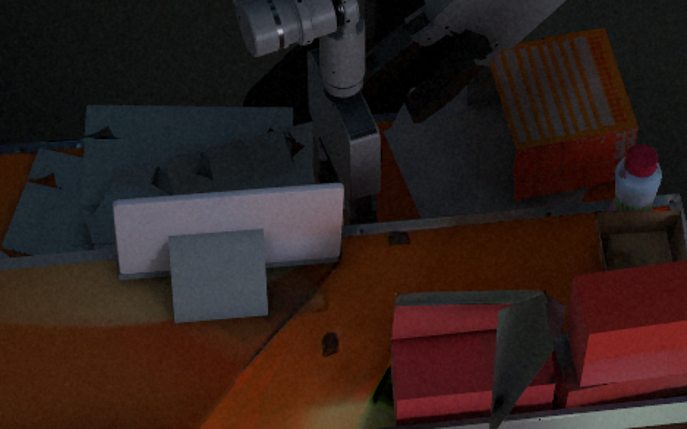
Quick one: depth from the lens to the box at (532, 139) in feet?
11.5

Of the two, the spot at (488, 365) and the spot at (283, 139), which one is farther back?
spot at (283, 139)

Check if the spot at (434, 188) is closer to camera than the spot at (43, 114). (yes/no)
yes

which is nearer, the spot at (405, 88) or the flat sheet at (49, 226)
flat sheet at (49, 226)

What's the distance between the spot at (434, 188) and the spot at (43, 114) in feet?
4.3

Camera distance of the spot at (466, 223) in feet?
10.5

